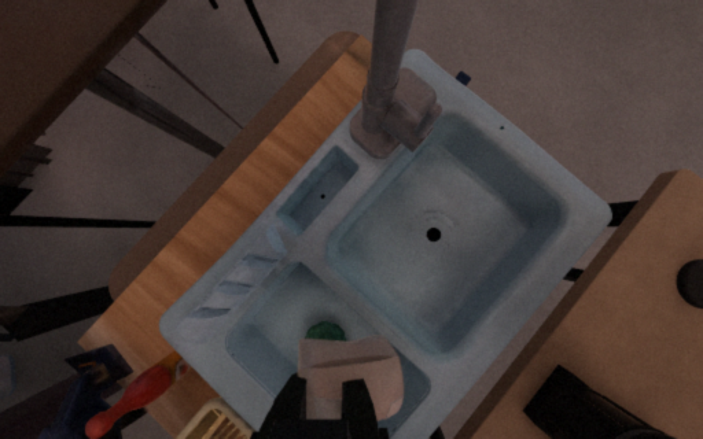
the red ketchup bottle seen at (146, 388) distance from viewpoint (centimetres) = 22
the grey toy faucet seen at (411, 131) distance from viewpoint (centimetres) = 16
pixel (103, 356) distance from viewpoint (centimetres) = 28
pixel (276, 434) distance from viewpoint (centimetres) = 7
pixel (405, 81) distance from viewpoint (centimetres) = 21
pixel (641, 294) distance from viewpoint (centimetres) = 31
